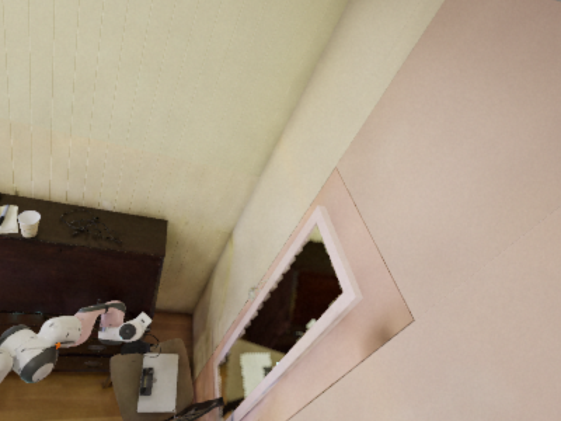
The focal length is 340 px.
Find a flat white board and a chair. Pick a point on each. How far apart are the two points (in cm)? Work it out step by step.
Flat white board: pixel (167, 364), depth ≈ 199.8 cm
Chair: pixel (122, 378), depth ≈ 186.8 cm
Gap across the image ≈ 21.2 cm
Depth gap = 199.8 − 186.8 = 13.0 cm
Straight-line distance = √(gap across the image² + depth gap²) = √(21.2² + 13.0²) = 24.9 cm
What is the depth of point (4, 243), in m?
1.59
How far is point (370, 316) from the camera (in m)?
0.94
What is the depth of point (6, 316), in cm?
162.6
